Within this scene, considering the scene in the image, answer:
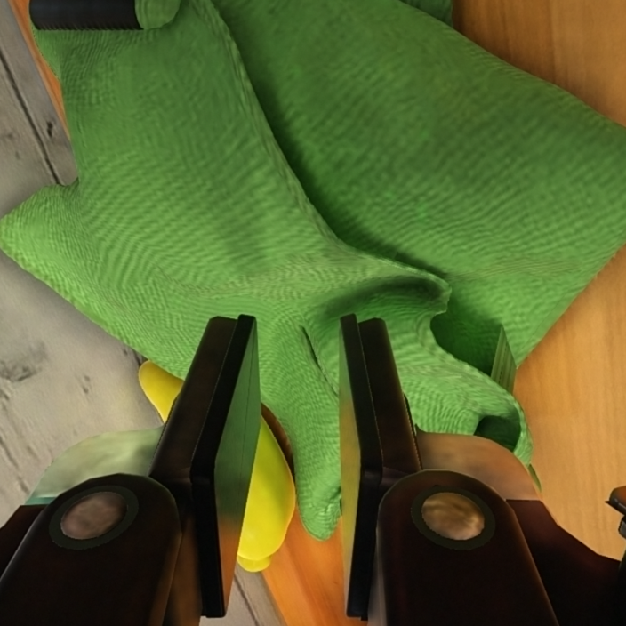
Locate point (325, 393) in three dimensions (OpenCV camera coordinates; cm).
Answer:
(0.3, 2.3, 15.9)

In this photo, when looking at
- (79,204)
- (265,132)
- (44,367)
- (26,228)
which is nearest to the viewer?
(265,132)

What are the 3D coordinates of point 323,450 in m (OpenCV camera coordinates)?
(0.003, 0.042, 0.169)

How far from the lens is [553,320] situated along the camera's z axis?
0.136 metres

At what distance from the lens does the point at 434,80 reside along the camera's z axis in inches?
3.87

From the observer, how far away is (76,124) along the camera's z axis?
0.114 meters

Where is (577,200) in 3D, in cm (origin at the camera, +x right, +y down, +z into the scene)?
(4.9, -2.1, 10.1)

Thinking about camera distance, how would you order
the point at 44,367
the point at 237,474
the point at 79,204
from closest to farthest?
the point at 237,474 < the point at 79,204 < the point at 44,367

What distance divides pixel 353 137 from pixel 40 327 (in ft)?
0.383

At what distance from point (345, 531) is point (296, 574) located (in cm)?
19.8

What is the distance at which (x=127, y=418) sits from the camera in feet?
0.633

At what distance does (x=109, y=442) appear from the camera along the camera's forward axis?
62 mm

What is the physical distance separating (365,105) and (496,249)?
3.9cm

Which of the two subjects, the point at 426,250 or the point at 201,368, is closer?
the point at 201,368

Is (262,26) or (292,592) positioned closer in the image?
(262,26)

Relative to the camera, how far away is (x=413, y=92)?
0.320 feet

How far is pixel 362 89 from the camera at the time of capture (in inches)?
3.95

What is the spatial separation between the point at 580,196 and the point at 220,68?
0.070 meters

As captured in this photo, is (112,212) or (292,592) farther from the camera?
(292,592)

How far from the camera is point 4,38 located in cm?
15.8

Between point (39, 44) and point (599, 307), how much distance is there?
6.10 inches

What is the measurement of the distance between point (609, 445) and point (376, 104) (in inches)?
4.61

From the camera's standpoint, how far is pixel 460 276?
0.126 m
